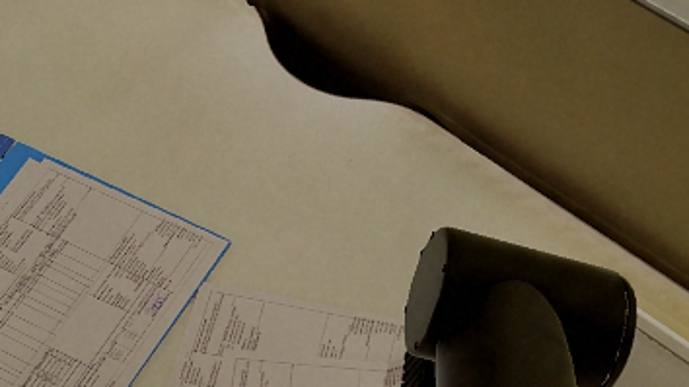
From the viewpoint of this photo, the spot at <390, 26> is 4.4 feet away.
Comparing the spot at <604, 325> and the spot at <146, 224>, the more distant object is the spot at <146, 224>.
The spot at <596, 175> lies at roughly 4.2 feet from the camera.
A string stretched from the spot at <596, 175> to the spot at <604, 325> would measure 1.6 feet.
